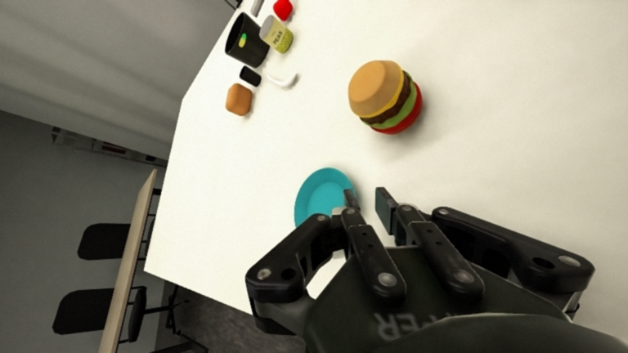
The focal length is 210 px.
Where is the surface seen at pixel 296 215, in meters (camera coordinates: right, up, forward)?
(-0.022, -0.049, 0.268)

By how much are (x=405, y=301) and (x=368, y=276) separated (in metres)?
0.01

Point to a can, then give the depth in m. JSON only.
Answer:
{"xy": [280, 42], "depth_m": 0.396}

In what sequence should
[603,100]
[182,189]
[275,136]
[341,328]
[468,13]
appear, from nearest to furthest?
[341,328] → [603,100] → [468,13] → [275,136] → [182,189]

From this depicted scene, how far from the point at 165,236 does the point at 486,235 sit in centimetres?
97.5

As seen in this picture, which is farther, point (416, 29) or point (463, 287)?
point (416, 29)

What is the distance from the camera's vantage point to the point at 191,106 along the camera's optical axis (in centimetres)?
100.2

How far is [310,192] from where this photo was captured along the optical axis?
0.882 ft

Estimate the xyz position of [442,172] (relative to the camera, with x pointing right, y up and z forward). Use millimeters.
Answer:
(104, 3, 169)

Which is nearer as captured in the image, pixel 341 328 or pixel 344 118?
pixel 341 328

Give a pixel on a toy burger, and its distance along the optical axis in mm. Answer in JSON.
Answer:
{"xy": [390, 110], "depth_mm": 170}

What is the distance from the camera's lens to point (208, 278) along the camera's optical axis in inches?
17.40

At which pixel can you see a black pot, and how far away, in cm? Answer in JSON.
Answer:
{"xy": [242, 42], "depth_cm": 44.2}

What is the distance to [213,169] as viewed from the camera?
0.57 meters

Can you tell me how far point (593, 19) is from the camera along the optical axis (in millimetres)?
129

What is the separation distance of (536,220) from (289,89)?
356 millimetres

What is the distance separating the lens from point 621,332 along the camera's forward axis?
0.328 feet

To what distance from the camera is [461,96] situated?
17.2 cm

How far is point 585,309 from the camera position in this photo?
0.11 m

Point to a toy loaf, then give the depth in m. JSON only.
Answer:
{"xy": [240, 102], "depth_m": 0.456}

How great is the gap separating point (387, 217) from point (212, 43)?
1.93 meters
